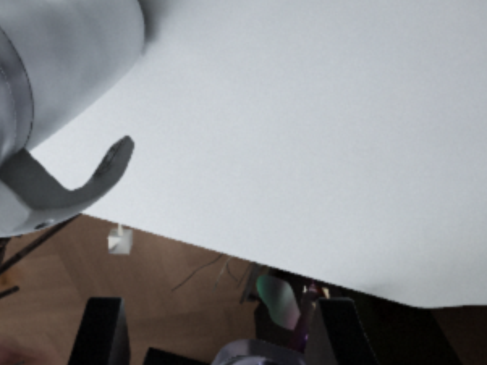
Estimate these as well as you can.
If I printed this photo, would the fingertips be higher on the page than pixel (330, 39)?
No.
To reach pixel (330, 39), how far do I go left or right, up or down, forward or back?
Right: 10 cm; up: 1 cm; forward: 27 cm.
